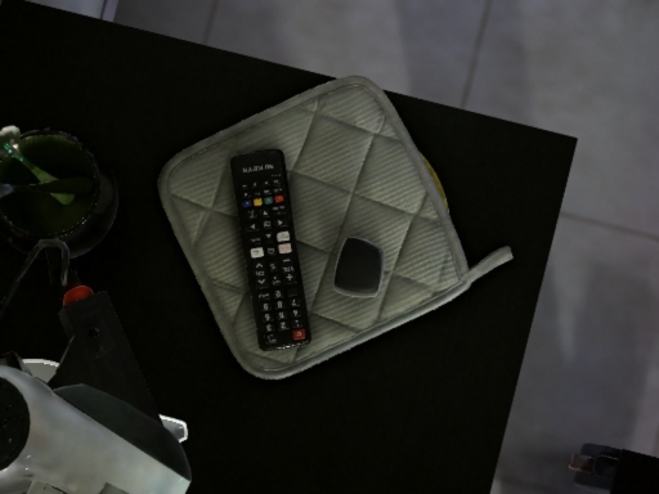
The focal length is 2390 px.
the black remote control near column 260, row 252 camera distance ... 196 centimeters
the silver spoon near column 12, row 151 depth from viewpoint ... 190 centimeters
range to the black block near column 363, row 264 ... 193 centimeters
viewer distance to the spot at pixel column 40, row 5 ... 203 centimeters
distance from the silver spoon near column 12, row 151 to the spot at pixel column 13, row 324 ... 17 centimeters
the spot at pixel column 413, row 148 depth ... 200 centimeters
